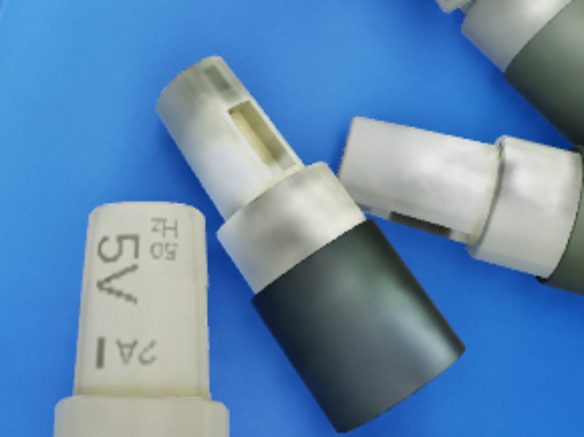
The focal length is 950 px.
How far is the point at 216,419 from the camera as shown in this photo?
0.105m

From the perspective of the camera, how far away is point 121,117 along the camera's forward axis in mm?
156

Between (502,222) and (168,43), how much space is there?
62mm

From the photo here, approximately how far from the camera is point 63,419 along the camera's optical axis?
103 mm

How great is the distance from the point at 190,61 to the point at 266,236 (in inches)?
1.59

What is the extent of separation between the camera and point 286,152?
14.1 centimetres

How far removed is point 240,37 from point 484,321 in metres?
0.061

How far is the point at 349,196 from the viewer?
0.471 ft

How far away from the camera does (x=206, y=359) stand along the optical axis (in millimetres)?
109

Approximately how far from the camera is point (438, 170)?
0.486 ft

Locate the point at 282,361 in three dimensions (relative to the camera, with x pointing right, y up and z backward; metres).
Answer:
(-0.002, -0.022, -0.152)

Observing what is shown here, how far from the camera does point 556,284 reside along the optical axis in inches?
5.92

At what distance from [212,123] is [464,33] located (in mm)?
51

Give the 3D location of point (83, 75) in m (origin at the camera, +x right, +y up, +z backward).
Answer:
(-0.035, 0.024, -0.157)
